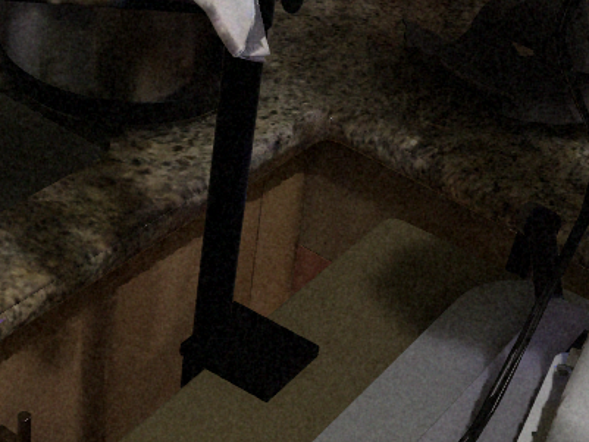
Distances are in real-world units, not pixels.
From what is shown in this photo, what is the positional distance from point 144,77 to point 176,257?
18.4 centimetres

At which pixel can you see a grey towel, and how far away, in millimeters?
[473,58], 1511 millimeters

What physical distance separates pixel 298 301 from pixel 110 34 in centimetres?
30.6

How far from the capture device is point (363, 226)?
1544 millimetres

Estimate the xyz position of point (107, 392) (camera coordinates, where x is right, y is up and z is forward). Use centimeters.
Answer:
(-17.9, -16.6, 143.9)

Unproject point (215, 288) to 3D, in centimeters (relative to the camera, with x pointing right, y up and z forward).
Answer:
(-6.0, -5.2, 113.3)

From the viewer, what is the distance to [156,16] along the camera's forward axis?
132.3 centimetres

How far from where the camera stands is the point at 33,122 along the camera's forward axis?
1.455 meters

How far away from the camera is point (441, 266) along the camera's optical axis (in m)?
1.287

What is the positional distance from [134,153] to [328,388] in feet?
1.127

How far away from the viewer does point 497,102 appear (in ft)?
4.986

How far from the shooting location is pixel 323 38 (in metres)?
1.585

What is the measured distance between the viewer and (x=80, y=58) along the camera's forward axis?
1.349 meters

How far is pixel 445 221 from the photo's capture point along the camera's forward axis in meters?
1.469

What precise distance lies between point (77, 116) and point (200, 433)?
0.412m
